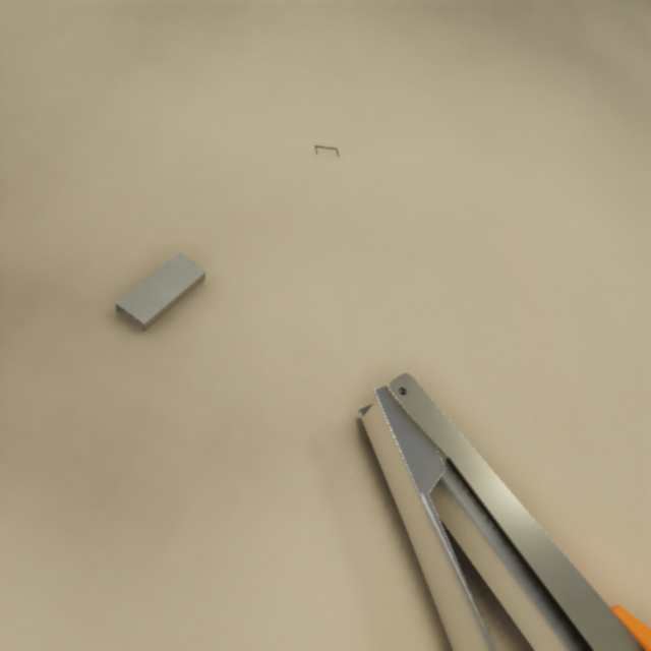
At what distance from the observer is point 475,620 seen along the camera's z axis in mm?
112

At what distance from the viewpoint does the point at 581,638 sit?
11.5cm

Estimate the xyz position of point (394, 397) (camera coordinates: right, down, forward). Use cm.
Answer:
(1.8, 1.9, 13.6)

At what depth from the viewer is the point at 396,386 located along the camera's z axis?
138mm

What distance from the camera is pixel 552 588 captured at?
120 millimetres

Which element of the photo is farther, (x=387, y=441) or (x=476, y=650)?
(x=387, y=441)

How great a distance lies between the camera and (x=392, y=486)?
0.445 ft

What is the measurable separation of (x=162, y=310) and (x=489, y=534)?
0.339 feet

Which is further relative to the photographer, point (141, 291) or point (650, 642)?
point (141, 291)

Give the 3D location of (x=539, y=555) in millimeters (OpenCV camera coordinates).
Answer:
(50, 54, 123)

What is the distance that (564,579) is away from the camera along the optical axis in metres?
0.122

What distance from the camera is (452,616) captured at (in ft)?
0.391

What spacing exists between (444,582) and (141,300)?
10.6 centimetres

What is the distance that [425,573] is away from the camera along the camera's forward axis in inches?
5.00

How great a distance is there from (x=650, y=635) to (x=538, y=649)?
0.98 inches

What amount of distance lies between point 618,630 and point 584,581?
1.2 centimetres
